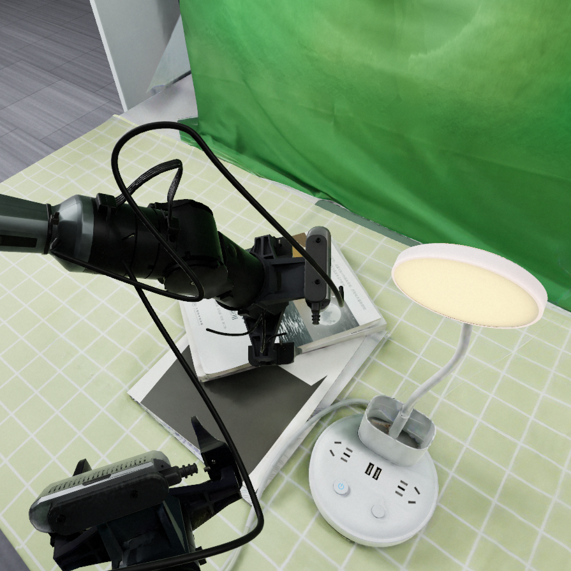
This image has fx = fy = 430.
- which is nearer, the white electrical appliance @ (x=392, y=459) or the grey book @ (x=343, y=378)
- the white electrical appliance
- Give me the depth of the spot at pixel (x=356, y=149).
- 28.0 inches
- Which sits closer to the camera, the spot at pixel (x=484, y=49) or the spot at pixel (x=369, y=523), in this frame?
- the spot at pixel (x=369, y=523)
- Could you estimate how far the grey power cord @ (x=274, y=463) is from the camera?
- 18.7 inches
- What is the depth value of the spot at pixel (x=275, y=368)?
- 22.4 inches
